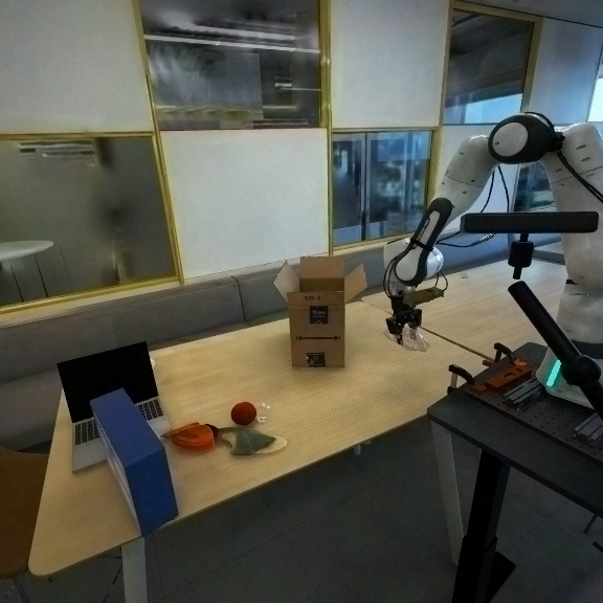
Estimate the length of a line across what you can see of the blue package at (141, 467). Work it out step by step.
Actual span ≈ 35.3 cm
Endpoints: (107, 393), (167, 522)
Span in the image = √((167 - 107)² + (522 - 393)²) = 142 px
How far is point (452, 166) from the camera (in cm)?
93.8
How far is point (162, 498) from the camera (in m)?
0.792
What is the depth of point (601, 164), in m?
0.748
